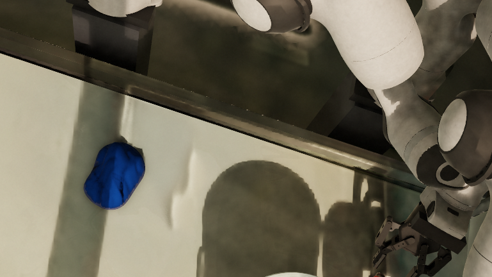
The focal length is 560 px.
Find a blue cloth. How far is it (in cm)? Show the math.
Location: (121, 163)
Endpoints: (99, 206), (130, 145)
Apparent size = √((130 − 99)² + (206 − 145)²) = 68 px
True size ≈ 14.2 cm
Distance from the camera = focal length × true size / apparent size = 560 × 14.2 / 68 = 116.9 cm
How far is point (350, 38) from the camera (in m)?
0.74
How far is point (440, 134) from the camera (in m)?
0.70
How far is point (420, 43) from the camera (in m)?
0.77
